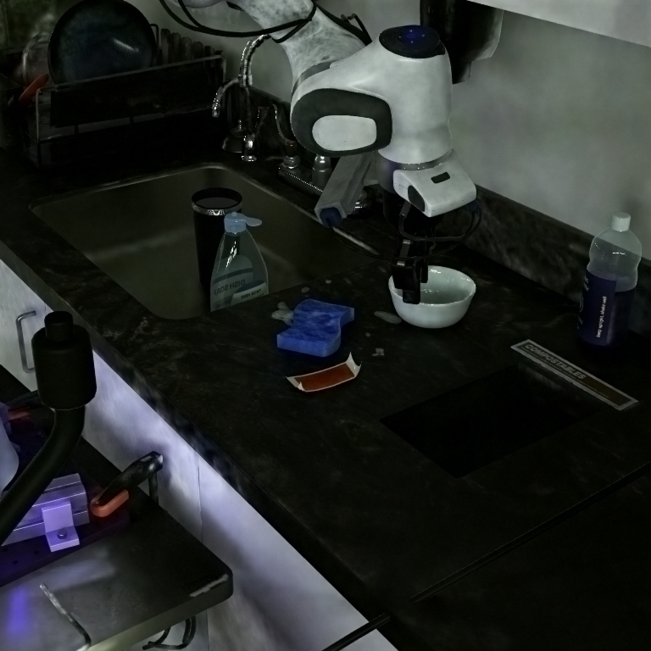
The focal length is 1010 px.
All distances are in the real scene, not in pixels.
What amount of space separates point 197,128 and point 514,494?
1224mm

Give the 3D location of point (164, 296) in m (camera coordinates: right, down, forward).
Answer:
(-0.280, -0.051, 1.771)

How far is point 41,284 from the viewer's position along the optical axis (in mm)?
1496

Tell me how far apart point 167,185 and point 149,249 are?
12.6 cm

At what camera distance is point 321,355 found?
1307mm

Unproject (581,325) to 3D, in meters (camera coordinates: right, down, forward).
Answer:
(0.338, -0.001, 1.341)

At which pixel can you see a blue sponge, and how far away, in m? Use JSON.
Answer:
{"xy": [311, 334], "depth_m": 1.320}

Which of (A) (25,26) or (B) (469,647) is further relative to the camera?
(A) (25,26)

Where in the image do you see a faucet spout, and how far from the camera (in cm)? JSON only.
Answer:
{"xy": [247, 75], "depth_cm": 167.8}

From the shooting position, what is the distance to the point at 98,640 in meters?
1.037

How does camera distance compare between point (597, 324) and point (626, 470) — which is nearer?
point (626, 470)

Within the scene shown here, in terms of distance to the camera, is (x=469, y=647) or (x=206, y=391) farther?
(x=206, y=391)

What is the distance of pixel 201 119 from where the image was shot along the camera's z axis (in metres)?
2.044

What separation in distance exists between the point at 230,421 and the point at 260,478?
11.4cm

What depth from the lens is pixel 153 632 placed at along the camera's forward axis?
1075mm

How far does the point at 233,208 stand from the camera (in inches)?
67.73

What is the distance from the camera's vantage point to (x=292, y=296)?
1.457m

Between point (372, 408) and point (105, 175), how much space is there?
88.7cm

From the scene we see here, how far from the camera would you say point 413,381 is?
1.262 metres

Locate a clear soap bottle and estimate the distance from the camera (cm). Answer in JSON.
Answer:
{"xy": [242, 258], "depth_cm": 148.4}

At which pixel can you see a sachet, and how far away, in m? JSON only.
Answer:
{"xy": [313, 383], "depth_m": 1.243}
